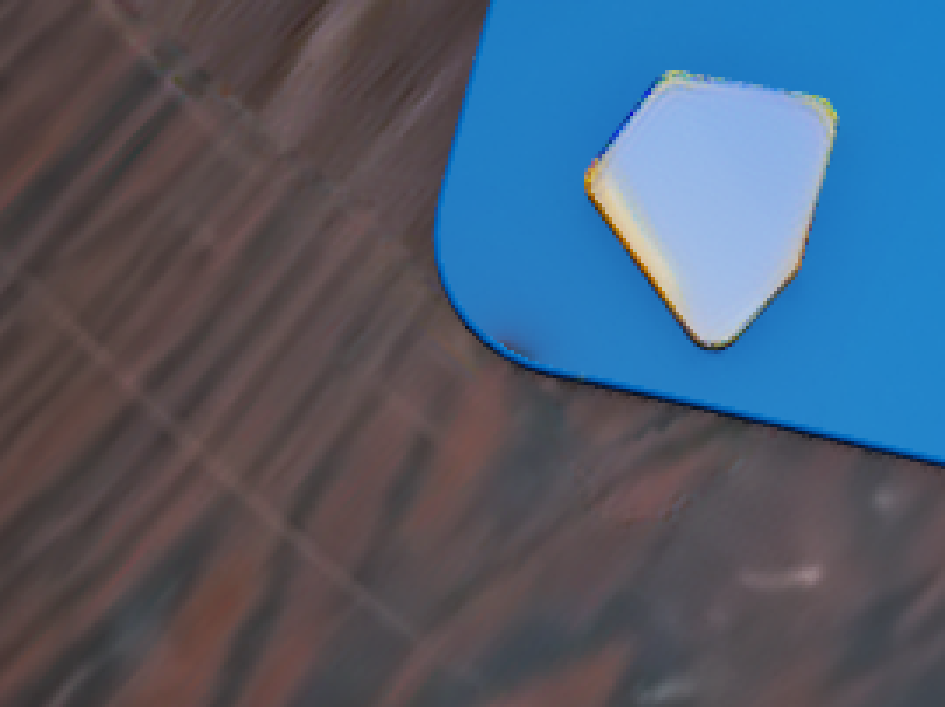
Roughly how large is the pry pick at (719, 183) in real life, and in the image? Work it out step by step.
Actual span ≈ 2.6 cm
Endpoints: (647, 280), (789, 91)
Apparent span = √((789 − 647)² + (280 − 91)²) = 236 px
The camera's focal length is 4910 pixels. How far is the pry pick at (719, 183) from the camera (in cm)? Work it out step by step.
Depth = focal length × actual span / apparent span = 4910 × 2.6 / 236 = 54.1 cm
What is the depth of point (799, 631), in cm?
52.3
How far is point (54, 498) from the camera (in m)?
0.517
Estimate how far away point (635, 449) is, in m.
0.526
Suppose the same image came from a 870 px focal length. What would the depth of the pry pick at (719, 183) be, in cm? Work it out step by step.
Depth = focal length × actual span / apparent span = 870 × 2.6 / 236 = 9.6 cm
